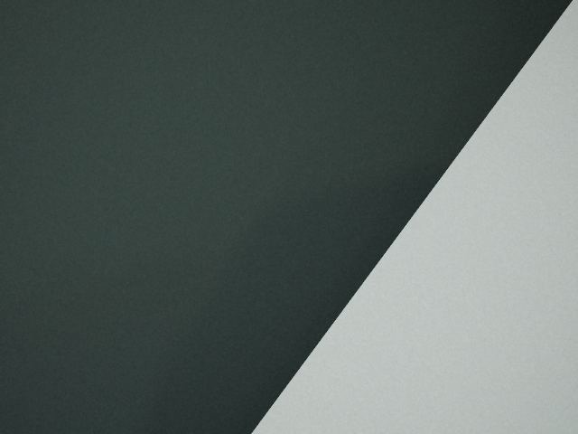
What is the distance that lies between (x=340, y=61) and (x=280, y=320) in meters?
0.61

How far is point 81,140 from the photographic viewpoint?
2.880 ft

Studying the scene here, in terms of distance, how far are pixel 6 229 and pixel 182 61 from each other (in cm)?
30.5

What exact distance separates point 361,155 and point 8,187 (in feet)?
2.01

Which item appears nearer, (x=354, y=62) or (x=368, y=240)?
(x=354, y=62)

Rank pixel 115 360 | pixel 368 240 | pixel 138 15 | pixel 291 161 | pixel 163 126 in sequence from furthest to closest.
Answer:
pixel 368 240, pixel 115 360, pixel 291 161, pixel 163 126, pixel 138 15

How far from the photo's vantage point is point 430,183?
57.75 inches

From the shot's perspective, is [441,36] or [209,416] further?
[209,416]

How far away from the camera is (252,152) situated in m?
1.08

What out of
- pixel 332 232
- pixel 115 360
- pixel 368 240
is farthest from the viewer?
pixel 368 240

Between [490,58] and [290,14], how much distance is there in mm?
506

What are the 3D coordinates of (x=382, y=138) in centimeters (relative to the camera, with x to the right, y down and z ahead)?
(16.4, -13.7, 125.7)

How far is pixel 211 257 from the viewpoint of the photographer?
118.8 centimetres

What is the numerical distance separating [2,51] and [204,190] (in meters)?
0.39

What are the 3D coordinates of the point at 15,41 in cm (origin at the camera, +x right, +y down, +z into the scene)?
(-28.5, -18.3, 74.6)

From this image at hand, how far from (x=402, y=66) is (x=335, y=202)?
27.9 cm

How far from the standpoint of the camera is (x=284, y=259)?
1.33 meters

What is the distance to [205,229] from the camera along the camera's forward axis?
3.708 feet

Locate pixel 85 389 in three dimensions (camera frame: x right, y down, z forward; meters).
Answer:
(-0.349, 0.294, 1.224)

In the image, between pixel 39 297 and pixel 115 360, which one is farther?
pixel 115 360

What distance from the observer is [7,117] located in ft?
2.62

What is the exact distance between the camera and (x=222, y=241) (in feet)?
3.86

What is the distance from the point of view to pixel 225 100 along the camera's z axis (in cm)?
97.4
